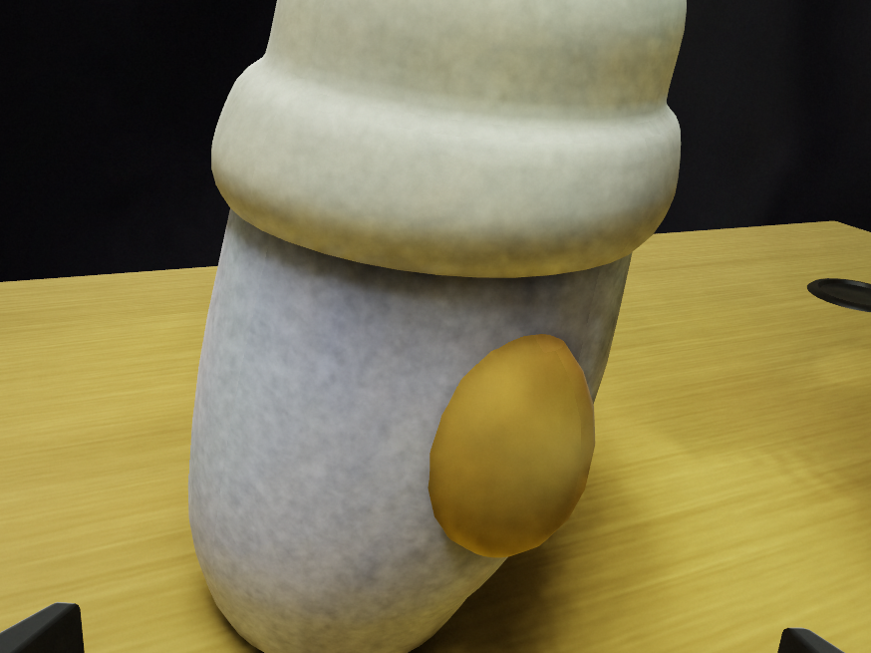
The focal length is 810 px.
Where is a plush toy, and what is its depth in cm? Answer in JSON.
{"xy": [468, 283], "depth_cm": 16.0}
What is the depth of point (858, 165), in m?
0.706
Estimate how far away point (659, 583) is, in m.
0.241
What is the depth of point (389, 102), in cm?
15.1
